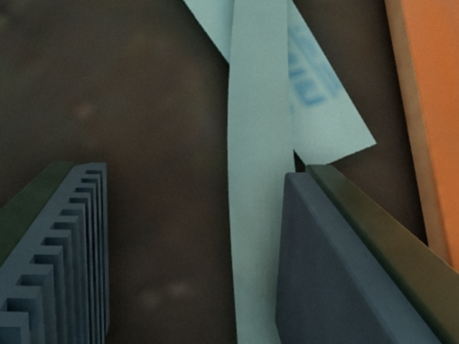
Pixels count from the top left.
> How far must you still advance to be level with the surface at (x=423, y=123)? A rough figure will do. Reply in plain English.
Still 2 centimetres.
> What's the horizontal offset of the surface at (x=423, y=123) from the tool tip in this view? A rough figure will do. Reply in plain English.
4 centimetres to the right or so.
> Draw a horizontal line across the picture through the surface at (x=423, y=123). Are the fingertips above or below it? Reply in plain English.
In the picture, the fingertips are below the surface at (x=423, y=123).
